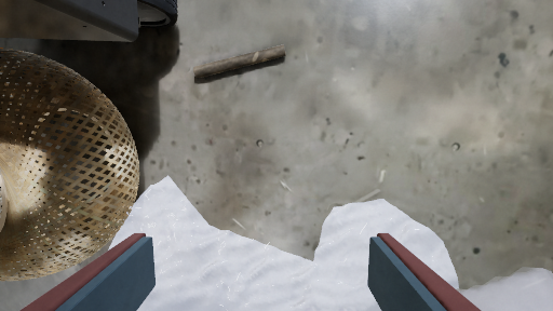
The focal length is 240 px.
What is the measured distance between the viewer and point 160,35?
504 millimetres

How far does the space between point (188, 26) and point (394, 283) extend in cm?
56.7

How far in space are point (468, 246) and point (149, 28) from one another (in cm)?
82.6

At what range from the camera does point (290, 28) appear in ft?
1.56

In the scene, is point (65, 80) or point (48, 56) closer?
point (65, 80)

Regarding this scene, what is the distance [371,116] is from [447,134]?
0.512ft

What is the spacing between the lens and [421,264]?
0.07 m

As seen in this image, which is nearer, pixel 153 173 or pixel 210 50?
pixel 210 50

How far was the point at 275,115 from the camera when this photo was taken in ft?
1.67

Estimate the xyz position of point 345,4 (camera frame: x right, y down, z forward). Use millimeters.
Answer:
(132, -289, 459)

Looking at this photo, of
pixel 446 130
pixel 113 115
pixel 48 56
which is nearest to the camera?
pixel 113 115

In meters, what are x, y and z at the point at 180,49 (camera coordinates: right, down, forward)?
(-0.202, -0.225, 0.505)

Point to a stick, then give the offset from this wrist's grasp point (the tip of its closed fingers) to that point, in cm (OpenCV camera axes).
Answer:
[279,49], offset (1.1, -24.3, 36.4)

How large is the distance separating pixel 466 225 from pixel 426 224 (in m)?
0.08

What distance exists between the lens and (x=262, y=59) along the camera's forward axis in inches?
18.70

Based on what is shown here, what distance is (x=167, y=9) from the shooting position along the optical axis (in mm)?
394

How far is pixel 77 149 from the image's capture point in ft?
1.22

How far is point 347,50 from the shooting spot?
473 millimetres
